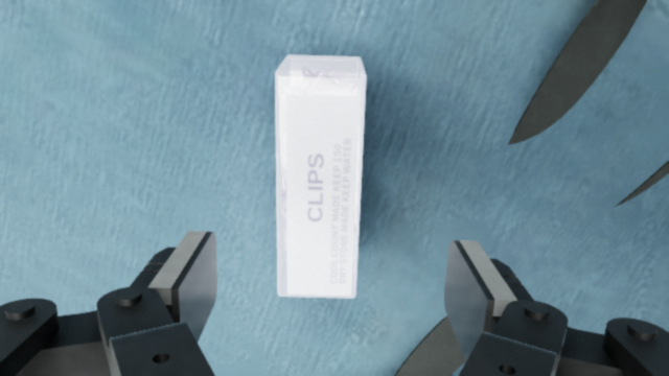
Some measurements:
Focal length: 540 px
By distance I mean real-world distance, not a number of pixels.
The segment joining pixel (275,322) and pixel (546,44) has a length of 17.7 cm.
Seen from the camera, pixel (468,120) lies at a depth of 23.3 cm.
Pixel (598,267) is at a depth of 25.7 cm.
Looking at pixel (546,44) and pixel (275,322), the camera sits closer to pixel (546,44).
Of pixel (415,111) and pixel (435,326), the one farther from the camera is pixel (435,326).
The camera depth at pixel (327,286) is 21.1 cm.
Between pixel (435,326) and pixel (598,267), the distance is 8.2 cm.
